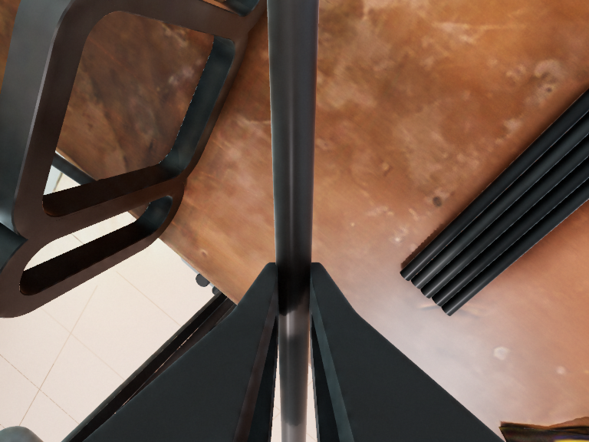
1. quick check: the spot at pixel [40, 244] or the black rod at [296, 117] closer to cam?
black rod at [296, 117]
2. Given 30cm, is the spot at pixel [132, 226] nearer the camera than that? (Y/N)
N
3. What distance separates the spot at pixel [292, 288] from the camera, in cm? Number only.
11.4
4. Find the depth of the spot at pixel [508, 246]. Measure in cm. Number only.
32.8
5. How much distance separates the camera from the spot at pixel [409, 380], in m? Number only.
0.062
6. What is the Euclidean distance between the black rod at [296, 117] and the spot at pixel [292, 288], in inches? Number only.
1.9
